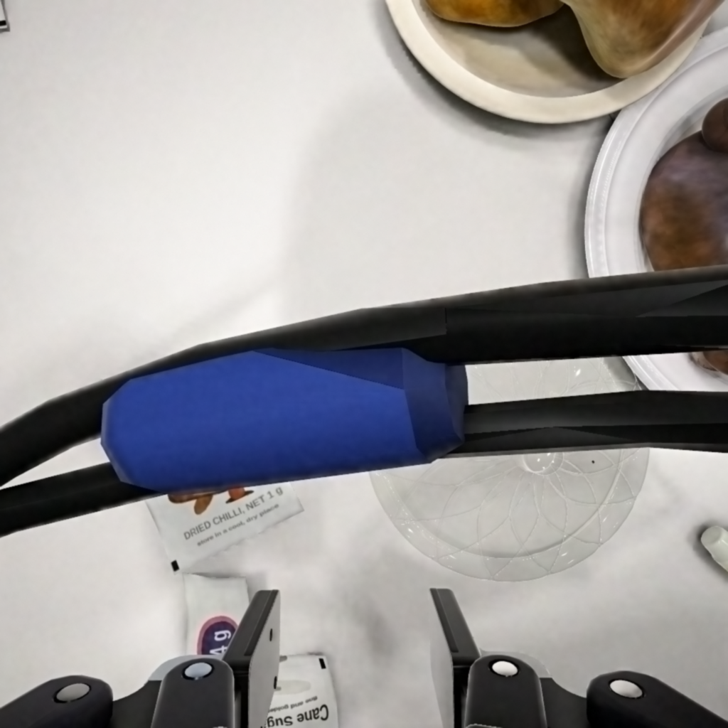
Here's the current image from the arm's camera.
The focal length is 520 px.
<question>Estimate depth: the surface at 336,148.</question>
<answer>about 23.5 centimetres</answer>
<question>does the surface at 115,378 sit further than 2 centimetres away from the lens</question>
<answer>yes</answer>
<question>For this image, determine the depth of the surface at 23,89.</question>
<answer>about 23.5 centimetres</answer>
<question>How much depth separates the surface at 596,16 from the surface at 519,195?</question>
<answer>about 5.1 centimetres</answer>
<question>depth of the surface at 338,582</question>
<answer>about 23.3 centimetres</answer>
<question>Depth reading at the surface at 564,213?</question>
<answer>about 23.5 centimetres</answer>
